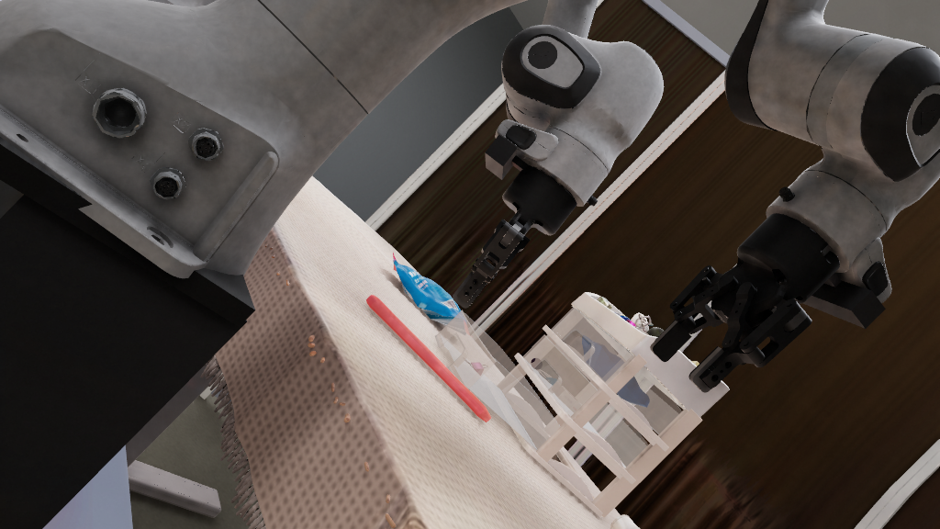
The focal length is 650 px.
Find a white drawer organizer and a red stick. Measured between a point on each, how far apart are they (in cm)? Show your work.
White drawer organizer: pixel (598, 351), depth ≈ 86.1 cm
Red stick: pixel (450, 379), depth ≈ 74.3 cm
Offset across the image ≈ 19.5 cm
Depth offset = 86.1 - 74.3 = 11.8 cm
Straight-line distance = √(offset across the image² + depth offset²) = √(19.5² + 11.8²) = 22.8 cm
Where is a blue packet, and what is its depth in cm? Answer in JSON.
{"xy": [418, 287], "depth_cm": 108.5}
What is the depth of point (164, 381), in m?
0.407
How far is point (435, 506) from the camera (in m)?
0.411
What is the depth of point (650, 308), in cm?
155.5
